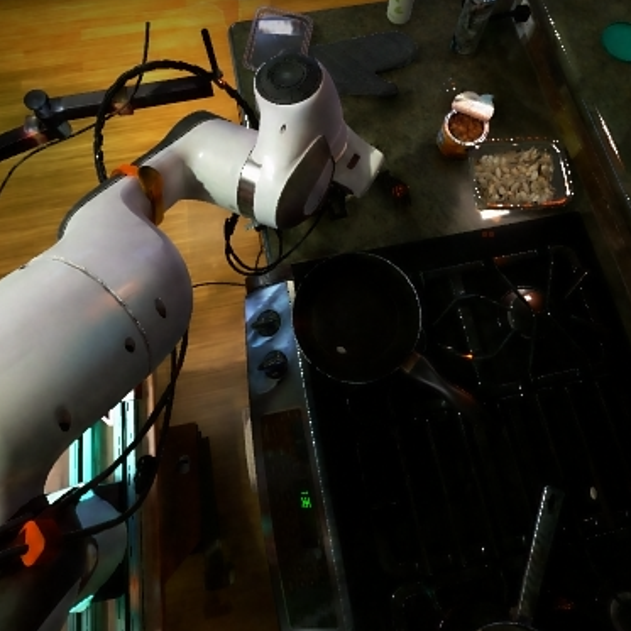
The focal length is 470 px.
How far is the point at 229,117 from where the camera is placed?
1.905 metres

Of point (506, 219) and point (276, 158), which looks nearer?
point (276, 158)

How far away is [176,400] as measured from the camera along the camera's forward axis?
68.00 inches

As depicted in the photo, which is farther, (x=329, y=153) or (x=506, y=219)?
(x=506, y=219)

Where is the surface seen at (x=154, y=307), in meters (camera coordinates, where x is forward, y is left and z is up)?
(0.318, 0.105, 0.009)

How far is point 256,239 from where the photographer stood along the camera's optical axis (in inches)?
71.56

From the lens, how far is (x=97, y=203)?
0.377 metres

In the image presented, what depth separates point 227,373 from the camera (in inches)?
68.48

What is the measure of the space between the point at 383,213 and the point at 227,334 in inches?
40.42

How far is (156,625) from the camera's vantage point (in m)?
0.899

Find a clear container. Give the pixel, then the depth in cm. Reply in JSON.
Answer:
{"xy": [564, 171], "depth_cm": 81.2}

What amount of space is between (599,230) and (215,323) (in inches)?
50.86

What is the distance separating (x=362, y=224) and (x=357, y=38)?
0.403m

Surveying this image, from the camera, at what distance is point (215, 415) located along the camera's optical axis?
1718 millimetres

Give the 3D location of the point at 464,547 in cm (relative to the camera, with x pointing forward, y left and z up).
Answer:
(76.2, -22.4, -33.6)

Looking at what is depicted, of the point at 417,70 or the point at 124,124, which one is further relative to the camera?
the point at 124,124

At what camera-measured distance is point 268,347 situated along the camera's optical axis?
856mm

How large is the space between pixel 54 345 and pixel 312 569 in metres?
0.650
